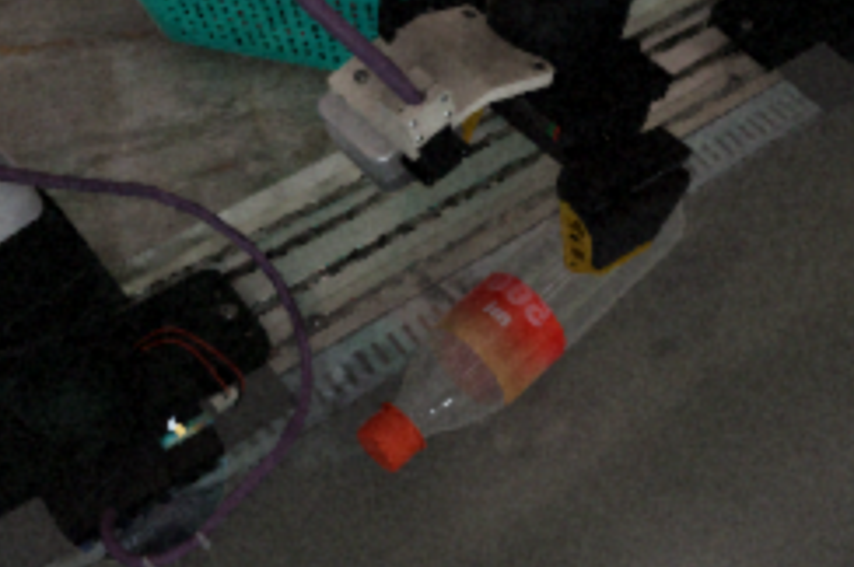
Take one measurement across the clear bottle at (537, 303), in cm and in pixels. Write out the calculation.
Physical size ≈ 6.0 cm
Endpoints: (500, 264), (573, 340)
Size in the image = √((573 − 500)² + (340 − 264)²) = 105 px
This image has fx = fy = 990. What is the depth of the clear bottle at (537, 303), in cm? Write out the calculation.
Distance = focal length × physical size / size in the image = 990 × 6.0 / 105 = 56.6 cm
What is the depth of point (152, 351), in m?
0.562
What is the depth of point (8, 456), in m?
0.522
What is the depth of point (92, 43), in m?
0.691
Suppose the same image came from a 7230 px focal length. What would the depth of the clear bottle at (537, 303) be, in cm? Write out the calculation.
Distance = focal length × physical size / size in the image = 7230 × 6.0 / 105 = 413.1 cm
